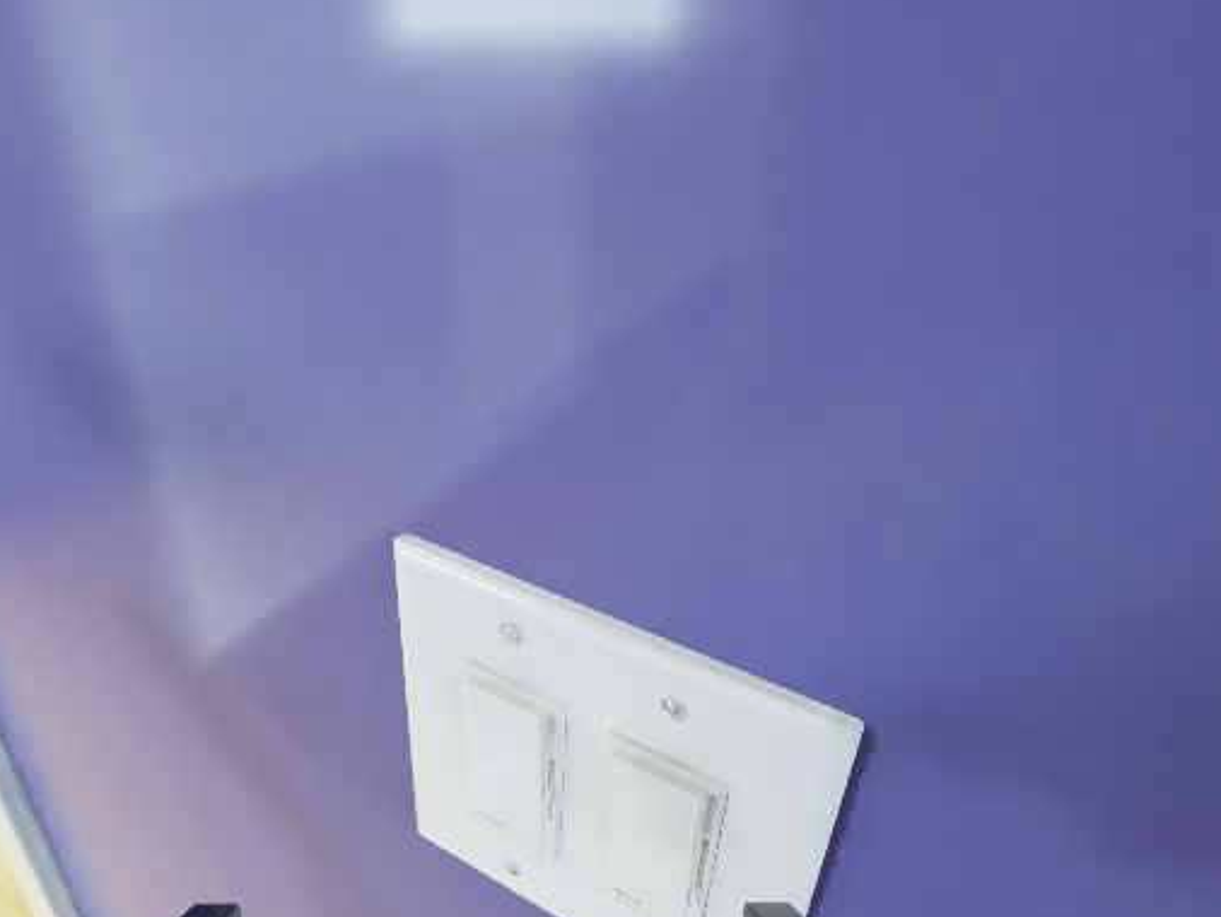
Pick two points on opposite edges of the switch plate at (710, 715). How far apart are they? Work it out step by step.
True size ≈ 12.5 cm
Edge pixels: (408, 710), (817, 878)
Size in the image = sqrt((817 - 408)^2 + (878 - 710)^2) = 442 px
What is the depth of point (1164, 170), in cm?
12.4
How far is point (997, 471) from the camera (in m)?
0.15
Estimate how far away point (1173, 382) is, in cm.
13.5
